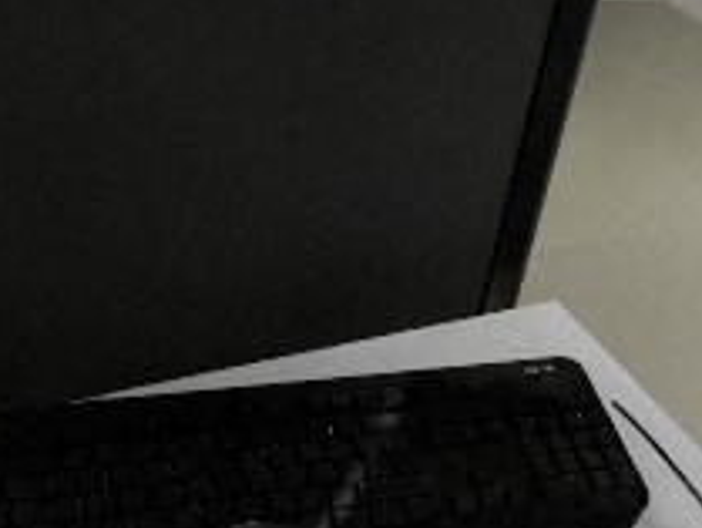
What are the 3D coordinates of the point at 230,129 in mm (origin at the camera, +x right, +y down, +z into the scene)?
(-88, -101, 724)

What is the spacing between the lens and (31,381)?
785 millimetres

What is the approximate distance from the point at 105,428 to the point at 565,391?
0.334m

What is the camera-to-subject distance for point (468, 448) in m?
0.686

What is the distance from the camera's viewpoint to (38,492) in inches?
24.68

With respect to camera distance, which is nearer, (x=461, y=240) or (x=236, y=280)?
(x=236, y=280)

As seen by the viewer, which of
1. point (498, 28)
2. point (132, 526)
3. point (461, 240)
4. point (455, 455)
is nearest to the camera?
point (132, 526)

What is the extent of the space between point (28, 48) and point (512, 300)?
1.745 feet

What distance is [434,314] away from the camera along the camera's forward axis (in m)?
0.943

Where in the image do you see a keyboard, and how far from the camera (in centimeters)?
(297, 455), 66.2 centimeters

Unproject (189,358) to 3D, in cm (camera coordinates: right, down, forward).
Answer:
(-13.2, 7.7, 84.0)

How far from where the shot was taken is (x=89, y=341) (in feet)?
2.576

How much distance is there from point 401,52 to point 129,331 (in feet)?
1.014

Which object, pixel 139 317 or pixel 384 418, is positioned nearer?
pixel 384 418

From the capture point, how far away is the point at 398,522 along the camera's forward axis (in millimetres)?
626

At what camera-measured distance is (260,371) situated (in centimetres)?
77.2

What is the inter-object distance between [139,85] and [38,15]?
0.268 ft

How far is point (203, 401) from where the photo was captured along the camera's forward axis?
69.4cm
